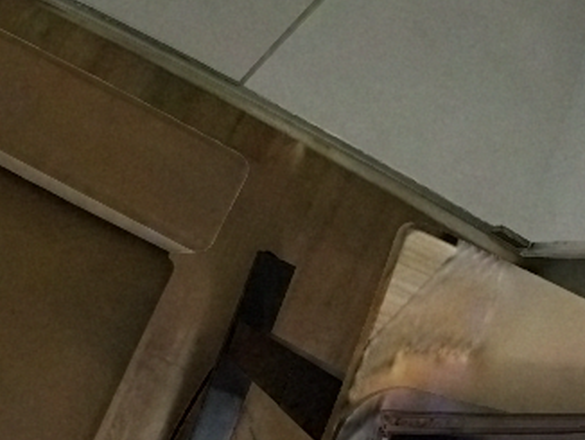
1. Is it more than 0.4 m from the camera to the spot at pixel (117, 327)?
yes
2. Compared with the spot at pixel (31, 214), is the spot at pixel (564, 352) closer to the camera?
yes
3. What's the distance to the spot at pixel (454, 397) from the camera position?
about 0.587 m
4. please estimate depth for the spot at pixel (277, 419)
about 1.310 m
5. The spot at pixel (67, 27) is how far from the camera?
about 1.213 m
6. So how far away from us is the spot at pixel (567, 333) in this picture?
about 0.629 m
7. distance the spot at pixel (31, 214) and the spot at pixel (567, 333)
about 0.639 m
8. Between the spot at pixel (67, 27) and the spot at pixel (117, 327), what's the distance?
about 0.725 m
